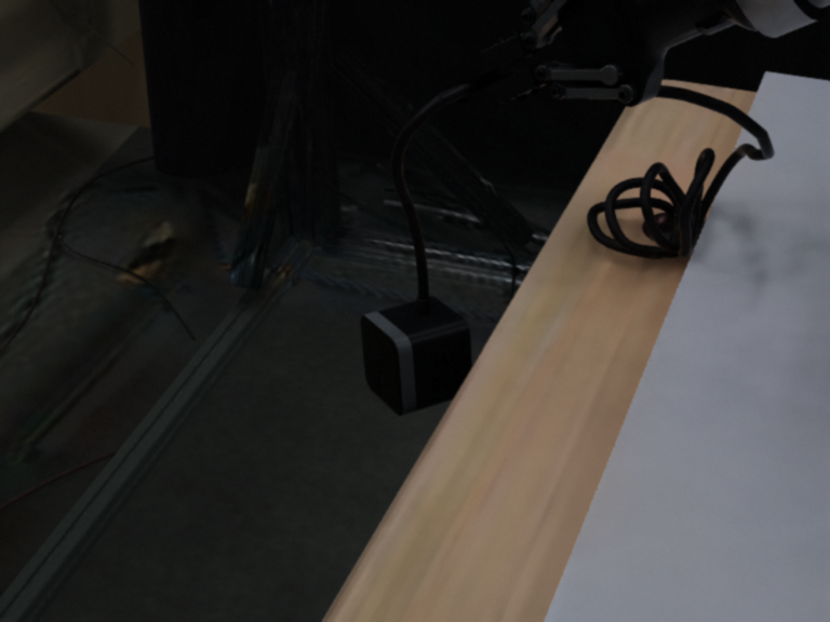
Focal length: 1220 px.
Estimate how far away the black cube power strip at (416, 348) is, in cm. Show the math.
True span: about 7.5 cm
Edges: (402, 304), (434, 405)
Span in the image = sqrt((434 - 402)^2 + (405 - 304)^2) = 106 px
Depth = focal length * true span / span in the image = 1220 * 7.5 / 106 = 86.3 cm
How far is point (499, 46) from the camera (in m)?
0.704
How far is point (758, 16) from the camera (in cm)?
59.8
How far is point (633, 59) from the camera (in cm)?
65.9
